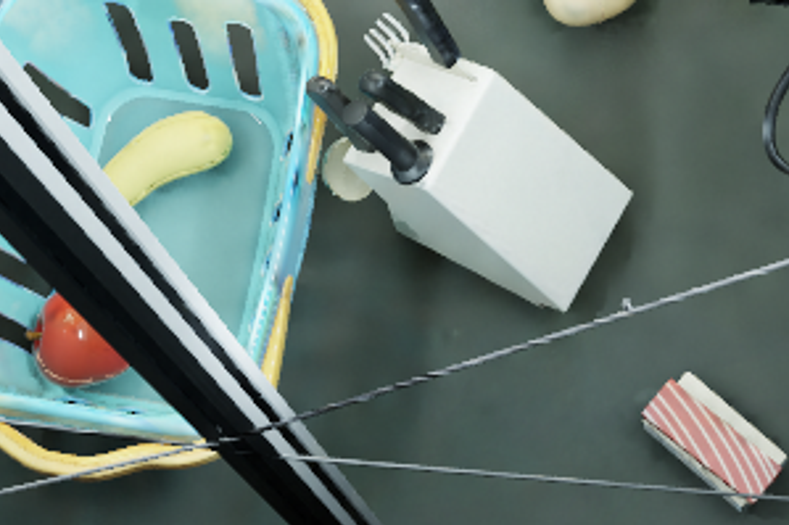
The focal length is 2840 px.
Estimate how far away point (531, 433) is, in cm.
153.4
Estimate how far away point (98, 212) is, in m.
0.672
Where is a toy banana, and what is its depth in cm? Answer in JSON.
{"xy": [178, 154], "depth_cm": 154.1}
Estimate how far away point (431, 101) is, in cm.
144.5
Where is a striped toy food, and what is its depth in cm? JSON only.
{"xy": [740, 455], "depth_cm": 149.3}
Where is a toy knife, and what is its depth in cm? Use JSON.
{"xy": [428, 32], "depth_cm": 140.2}
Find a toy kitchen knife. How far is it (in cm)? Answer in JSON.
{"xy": [407, 101], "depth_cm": 140.7}
